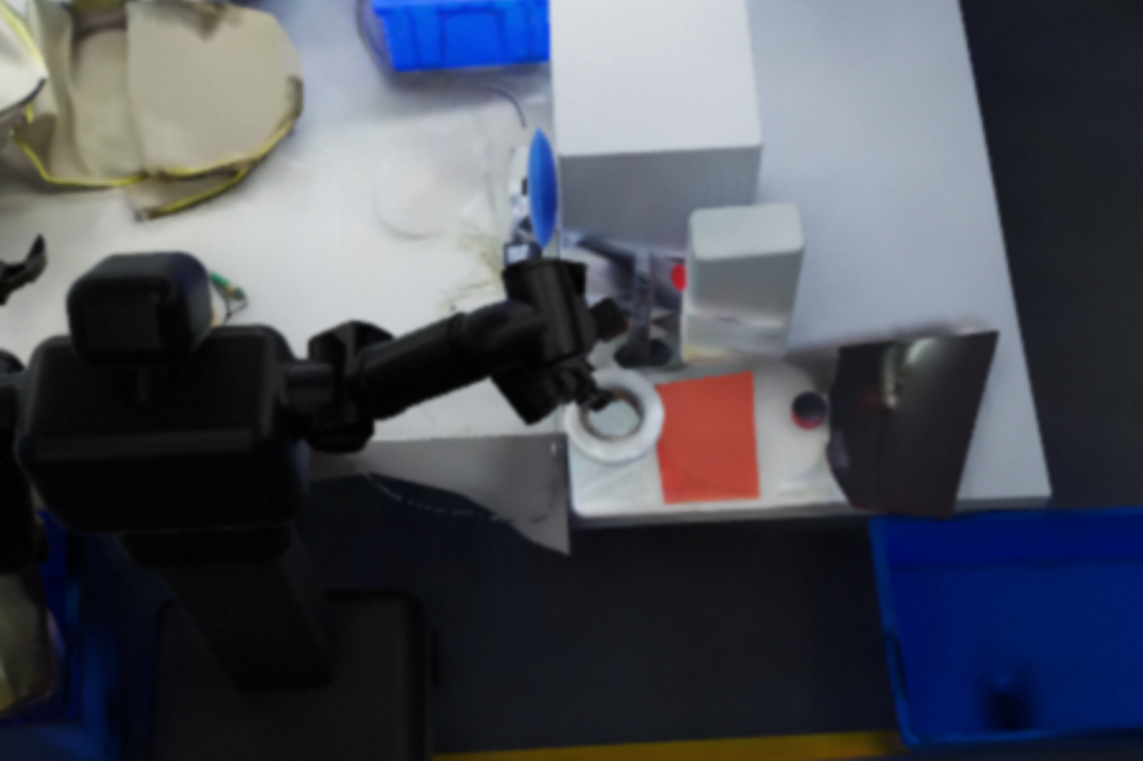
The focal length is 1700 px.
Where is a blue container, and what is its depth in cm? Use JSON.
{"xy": [968, 635], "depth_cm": 304.5}
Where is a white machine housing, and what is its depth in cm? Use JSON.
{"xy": [675, 77], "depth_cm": 229.5}
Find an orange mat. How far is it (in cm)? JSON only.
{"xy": [691, 451], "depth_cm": 253.1}
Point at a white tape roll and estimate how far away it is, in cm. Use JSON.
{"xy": [596, 449], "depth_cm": 244.2}
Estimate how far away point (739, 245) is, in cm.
231.8
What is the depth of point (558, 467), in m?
2.605
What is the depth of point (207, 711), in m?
2.840
